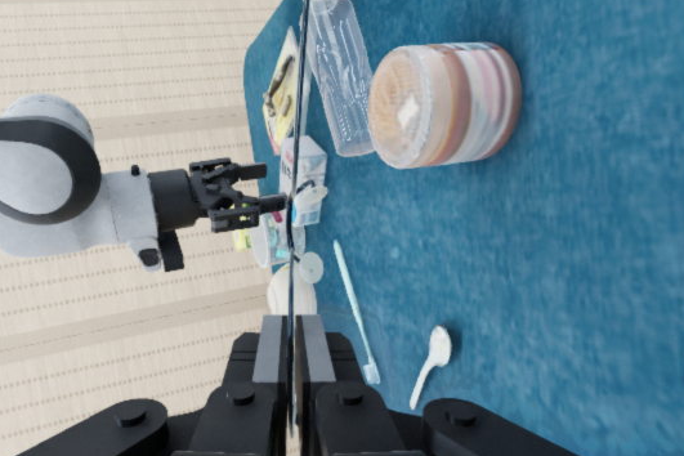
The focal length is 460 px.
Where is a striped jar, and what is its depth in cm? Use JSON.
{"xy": [474, 77], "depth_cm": 28.8}
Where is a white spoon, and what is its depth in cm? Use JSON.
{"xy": [442, 343], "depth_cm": 42.7}
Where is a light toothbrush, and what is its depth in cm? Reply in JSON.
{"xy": [370, 375], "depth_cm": 55.9}
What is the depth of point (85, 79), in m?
1.223
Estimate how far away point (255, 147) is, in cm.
88.6
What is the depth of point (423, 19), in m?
0.375
